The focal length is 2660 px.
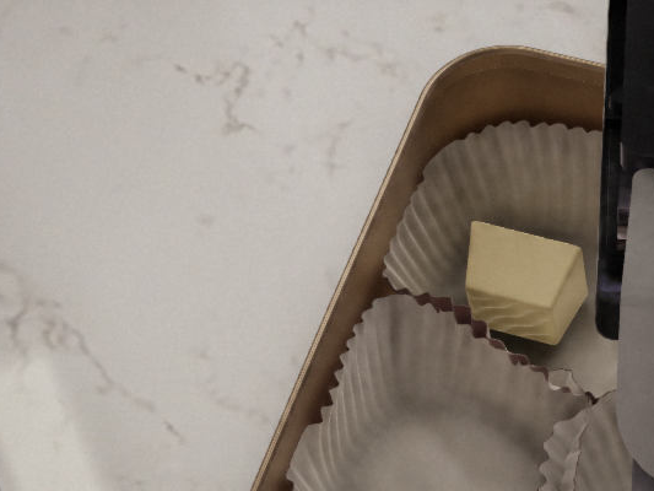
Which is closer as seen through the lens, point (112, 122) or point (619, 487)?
point (619, 487)

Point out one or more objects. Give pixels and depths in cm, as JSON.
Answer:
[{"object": "white square chocolate", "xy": [535, 276], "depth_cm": 63.0}]

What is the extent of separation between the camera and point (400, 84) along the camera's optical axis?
2.307ft

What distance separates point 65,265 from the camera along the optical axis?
2.218ft

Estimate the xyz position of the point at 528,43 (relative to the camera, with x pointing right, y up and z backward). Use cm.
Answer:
(5.4, 5.4, -70.8)

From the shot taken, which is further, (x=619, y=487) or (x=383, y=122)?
(x=383, y=122)

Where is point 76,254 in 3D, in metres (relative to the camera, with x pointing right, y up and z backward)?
(-0.064, -0.002, -0.678)

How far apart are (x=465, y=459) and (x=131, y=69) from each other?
0.153 metres

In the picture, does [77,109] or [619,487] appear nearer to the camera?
[619,487]

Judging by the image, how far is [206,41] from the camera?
2.350 ft

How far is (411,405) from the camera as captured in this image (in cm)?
64.0

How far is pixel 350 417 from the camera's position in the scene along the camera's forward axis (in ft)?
2.057

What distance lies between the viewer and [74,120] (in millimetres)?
703

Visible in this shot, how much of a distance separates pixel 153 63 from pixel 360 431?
0.440ft

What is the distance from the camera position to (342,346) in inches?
24.41

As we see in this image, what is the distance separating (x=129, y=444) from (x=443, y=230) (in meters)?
0.094

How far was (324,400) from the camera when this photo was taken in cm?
61.6

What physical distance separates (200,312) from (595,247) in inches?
3.94
